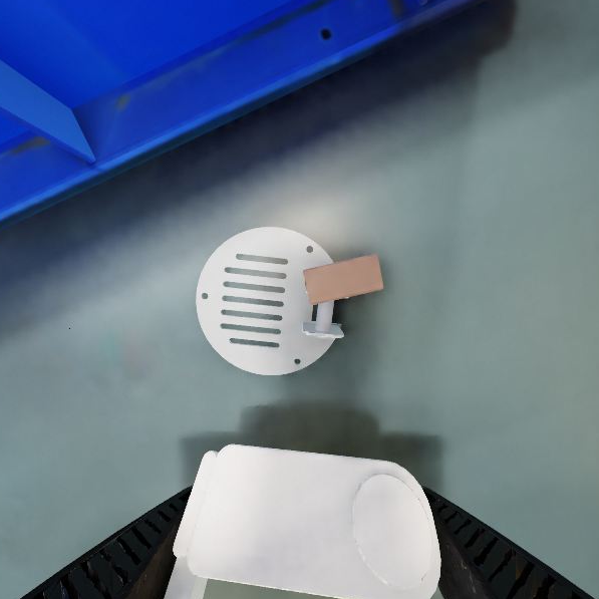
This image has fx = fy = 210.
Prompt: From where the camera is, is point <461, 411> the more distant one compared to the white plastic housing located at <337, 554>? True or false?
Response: true

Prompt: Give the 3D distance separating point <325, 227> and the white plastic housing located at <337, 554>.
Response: It comes to 11.2 centimetres.

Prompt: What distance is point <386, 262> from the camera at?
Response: Roughly 9.9 centimetres.

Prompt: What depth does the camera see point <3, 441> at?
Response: I'd estimate 11.8 centimetres.

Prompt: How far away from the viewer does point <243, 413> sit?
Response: Point <243, 413> sits about 11.0 centimetres away.

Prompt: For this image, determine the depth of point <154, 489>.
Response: Maybe 11.7 centimetres.

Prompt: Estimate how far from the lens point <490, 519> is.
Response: It's roughly 11.0 centimetres from the lens.

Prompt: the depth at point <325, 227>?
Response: That's 9.9 centimetres.

